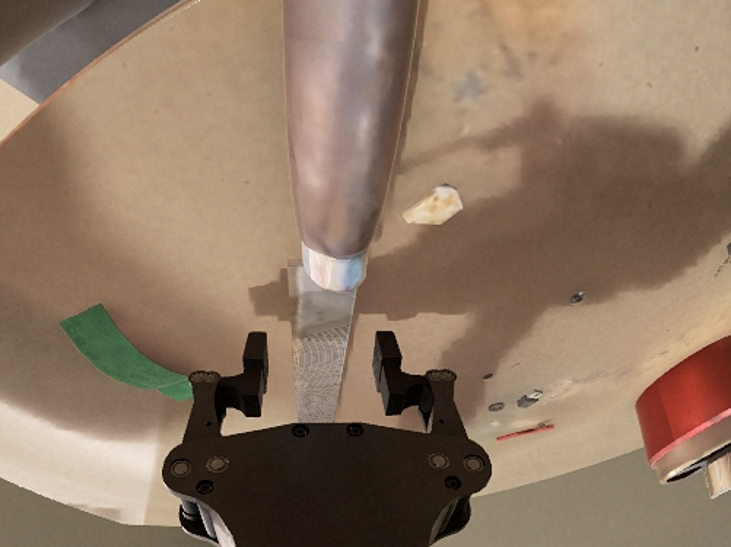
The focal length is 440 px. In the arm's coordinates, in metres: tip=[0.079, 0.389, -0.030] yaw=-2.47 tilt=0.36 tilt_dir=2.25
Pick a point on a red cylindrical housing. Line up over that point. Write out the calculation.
Red cylindrical housing: at (711, 398)
Spot straight below the gripper: (320, 333)
Offset right in the picture ≈ 0.296 m
Offset up in the picture ≈ -0.070 m
Picture right, in the arm's axes = (cos(yaw), sin(yaw)) = (cos(-2.47), sin(-2.47)) = (-0.783, -0.622)
Picture up, in the arm's axes = (-sin(yaw), cos(yaw)) = (0.622, -0.783)
Move = offset right · picture right + offset up · picture up = 0.296 · (-0.783, -0.622) + (-0.070) · (0.622, -0.783) = (-0.275, -0.129) m
Goal = tip + move = (0.079, 0.389) + (-0.275, -0.129) = (-0.196, 0.260) m
Length of the move = √((-0.275)² + (-0.129)²) = 0.304 m
Lined up already (within 0.02 m)? 0.304 ≥ 0.02, so no
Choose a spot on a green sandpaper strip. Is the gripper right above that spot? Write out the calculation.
Green sandpaper strip: at (97, 328)
Spot straight below the gripper: (320, 333)
Offset right in the picture ≈ -0.108 m
Offset up in the picture ≈ -0.016 m
Picture right, in the arm's axes = (cos(yaw), sin(yaw)) = (cos(-2.47), sin(-2.47)) = (-0.783, -0.622)
Picture up, in the arm's axes = (-sin(yaw), cos(yaw)) = (0.622, -0.783)
Move = offset right · picture right + offset up · picture up = -0.108 · (-0.783, -0.622) + (-0.016) · (0.622, -0.783) = (0.075, 0.080) m
Goal = tip + move = (0.079, 0.389) + (0.075, 0.080) = (0.154, 0.469) m
Length of the move = √(0.075² + 0.080²) = 0.110 m
Lined up (within 0.02 m)? 0.110 ≥ 0.02, so no
